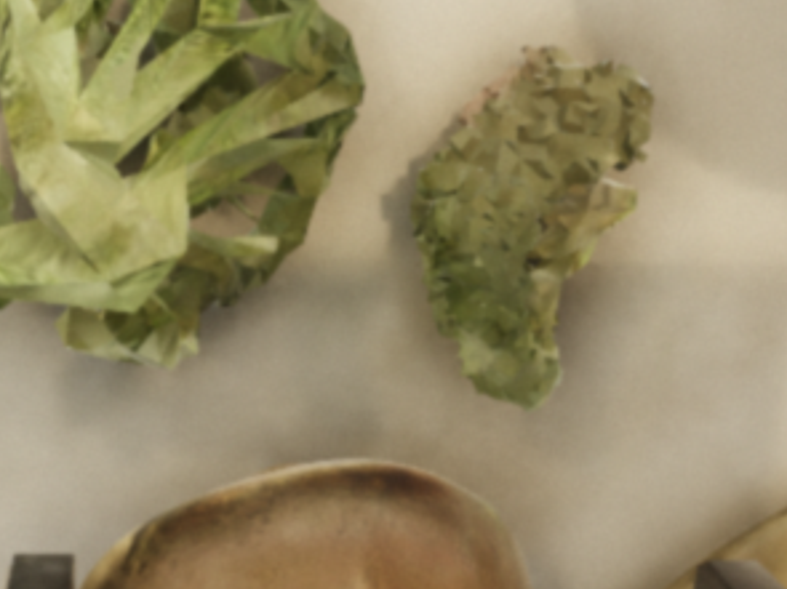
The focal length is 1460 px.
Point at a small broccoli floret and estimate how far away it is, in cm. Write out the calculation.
Location: (465, 225)
Opposite edges: (459, 345), (582, 64)
Apparent size = sqrt((582 - 459)^2 + (345 - 64)^2) = 307 px
True size: about 3.3 cm
Depth = focal length * true size / apparent size = 1460 * 3.3 / 307 = 15.7 cm
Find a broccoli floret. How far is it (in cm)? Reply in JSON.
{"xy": [97, 115], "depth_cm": 14.5}
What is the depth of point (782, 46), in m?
0.168
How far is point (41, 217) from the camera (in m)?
0.149
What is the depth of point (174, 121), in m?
0.172
